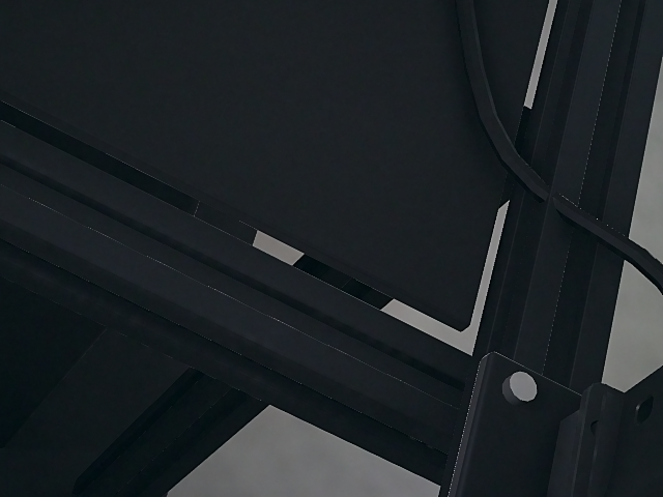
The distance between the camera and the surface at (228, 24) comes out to 53.4 cm.
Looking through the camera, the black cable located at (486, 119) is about 55.5 cm away.
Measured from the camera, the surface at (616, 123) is 56.2 cm away.
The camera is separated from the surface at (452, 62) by 57.0 cm.
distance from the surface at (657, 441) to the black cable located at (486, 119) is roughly 15.2 cm
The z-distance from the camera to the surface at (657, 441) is 43.7 cm.
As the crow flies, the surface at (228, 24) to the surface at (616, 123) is 13.2 cm.
